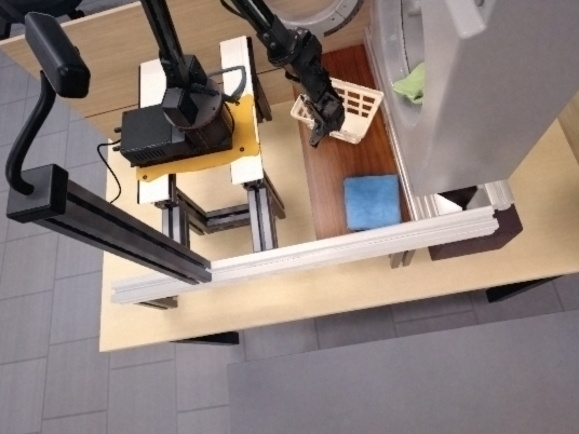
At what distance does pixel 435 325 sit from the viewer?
136.4cm

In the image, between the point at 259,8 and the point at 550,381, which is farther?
the point at 550,381

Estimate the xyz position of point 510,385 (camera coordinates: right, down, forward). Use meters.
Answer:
(0.401, 0.306, 0.635)

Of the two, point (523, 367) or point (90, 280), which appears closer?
point (523, 367)

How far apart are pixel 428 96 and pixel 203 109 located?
340mm

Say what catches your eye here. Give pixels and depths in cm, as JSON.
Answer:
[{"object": "white plastic basket", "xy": [360, 124], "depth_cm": 71.9}, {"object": "blue cloth", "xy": [371, 193], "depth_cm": 67.2}]

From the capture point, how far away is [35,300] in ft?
5.832

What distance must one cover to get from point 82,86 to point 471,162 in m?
0.485

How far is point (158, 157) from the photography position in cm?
65.9

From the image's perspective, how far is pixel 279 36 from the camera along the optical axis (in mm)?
435

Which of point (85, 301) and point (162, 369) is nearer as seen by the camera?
point (162, 369)

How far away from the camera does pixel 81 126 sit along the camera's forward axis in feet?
6.937

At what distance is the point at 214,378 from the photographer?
1471mm

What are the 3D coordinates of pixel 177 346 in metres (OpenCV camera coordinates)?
(-0.472, 0.549, 1.551)

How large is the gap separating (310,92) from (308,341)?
1159 millimetres

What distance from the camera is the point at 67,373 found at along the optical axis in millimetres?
1613

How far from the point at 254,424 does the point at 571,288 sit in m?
1.280

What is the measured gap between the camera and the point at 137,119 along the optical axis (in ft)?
2.164
